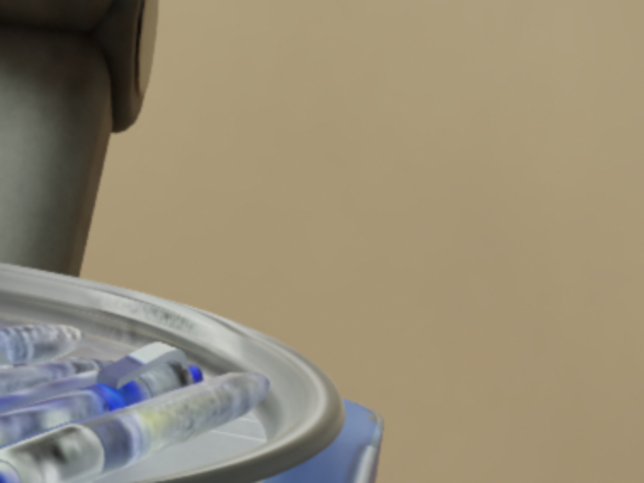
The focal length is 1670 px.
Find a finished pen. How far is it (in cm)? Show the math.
Location: (106, 453)
Edges: (103, 413), (123, 467)
Apparent size = √((123 − 103)² + (467 − 413)²) = 58 px
Real size ≈ 1.0 cm
Depth = focal length × real size ÷ apparent size = 1670 × 1.0 ÷ 58 = 28.8 cm
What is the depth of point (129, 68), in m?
1.201
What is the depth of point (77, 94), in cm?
115.1
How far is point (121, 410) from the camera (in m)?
0.293
